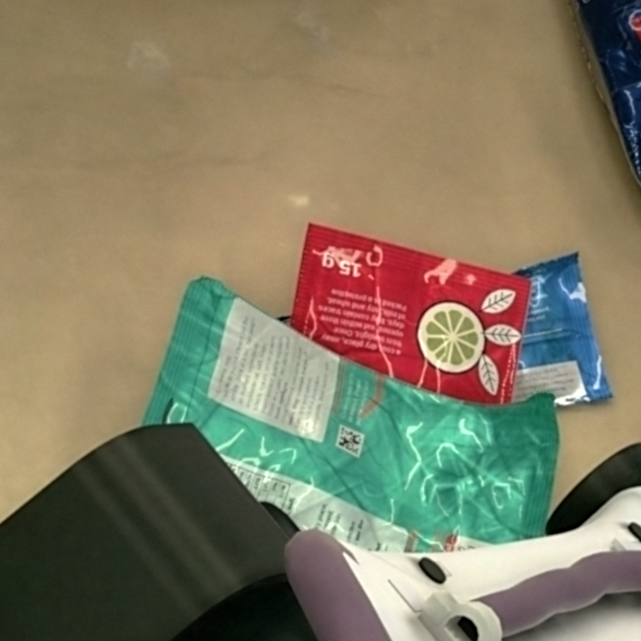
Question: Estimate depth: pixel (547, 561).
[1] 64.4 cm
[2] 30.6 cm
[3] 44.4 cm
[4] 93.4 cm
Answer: 3

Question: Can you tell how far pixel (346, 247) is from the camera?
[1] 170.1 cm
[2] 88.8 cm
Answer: 2

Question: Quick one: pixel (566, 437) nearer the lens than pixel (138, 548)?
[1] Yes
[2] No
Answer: 2

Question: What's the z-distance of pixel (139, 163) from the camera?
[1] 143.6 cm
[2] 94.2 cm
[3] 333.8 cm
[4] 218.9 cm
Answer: 2

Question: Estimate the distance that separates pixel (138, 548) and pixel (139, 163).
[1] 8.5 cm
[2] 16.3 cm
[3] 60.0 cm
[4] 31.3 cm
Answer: 3

